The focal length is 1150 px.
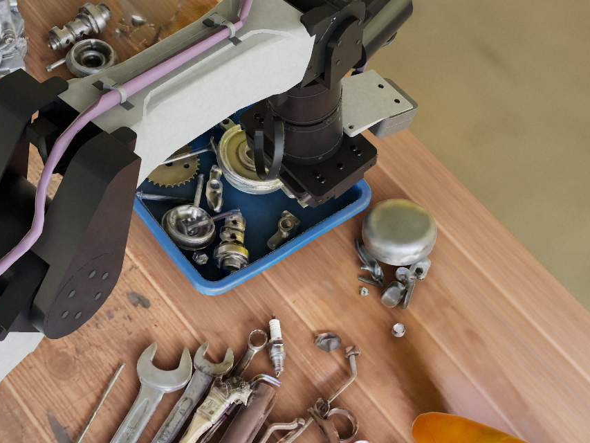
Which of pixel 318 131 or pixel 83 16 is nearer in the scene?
pixel 318 131

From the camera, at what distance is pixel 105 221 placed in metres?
0.621

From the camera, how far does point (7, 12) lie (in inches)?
41.83

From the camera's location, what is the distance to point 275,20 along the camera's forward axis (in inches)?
28.47

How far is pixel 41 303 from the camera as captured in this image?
62.9 centimetres

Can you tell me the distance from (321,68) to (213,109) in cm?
11.2

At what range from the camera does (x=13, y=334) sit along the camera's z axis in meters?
0.648

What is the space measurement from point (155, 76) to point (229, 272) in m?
0.358

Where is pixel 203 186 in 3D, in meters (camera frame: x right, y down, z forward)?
(-0.084, -0.032, 1.057)

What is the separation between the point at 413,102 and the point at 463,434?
0.274 meters

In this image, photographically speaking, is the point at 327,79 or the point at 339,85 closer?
the point at 327,79

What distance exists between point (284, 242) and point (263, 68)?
1.096 feet

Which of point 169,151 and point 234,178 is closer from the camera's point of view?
point 169,151

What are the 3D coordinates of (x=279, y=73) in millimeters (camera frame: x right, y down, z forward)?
(-10, -95, 733)

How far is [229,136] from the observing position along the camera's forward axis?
3.493 ft

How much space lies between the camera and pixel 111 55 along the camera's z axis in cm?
112.2

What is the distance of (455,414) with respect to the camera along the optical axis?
919mm
